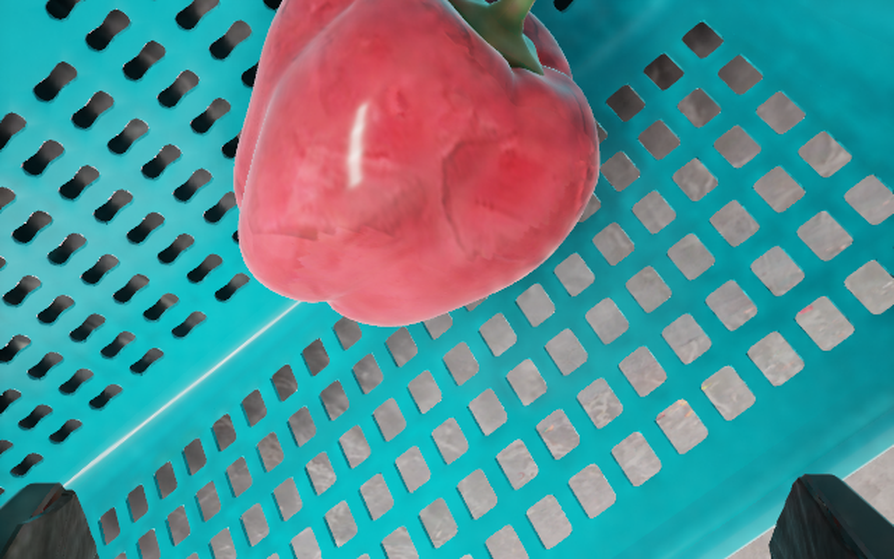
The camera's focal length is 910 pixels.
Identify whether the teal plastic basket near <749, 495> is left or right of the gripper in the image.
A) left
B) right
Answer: B
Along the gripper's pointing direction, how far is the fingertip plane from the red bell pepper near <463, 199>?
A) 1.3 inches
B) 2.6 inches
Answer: B
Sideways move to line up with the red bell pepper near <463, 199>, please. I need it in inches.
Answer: 0.2 inches to the right.
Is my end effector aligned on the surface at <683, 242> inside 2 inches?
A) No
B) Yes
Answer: A
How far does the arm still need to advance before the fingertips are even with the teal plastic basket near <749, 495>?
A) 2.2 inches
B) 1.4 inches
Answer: B
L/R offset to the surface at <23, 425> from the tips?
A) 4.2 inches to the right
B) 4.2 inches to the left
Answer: B
